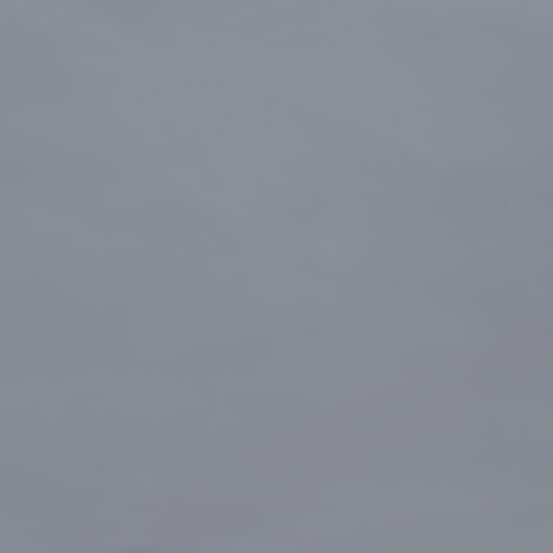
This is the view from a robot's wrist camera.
depth of the spot at (441, 511)
Measure in centimeters. 11.2
What distance separates the spot at (161, 537) from the camera in centimeters? 11.4
What depth would a depth sensor at the camera report for the spot at (447, 3) in centimeters? 9.7
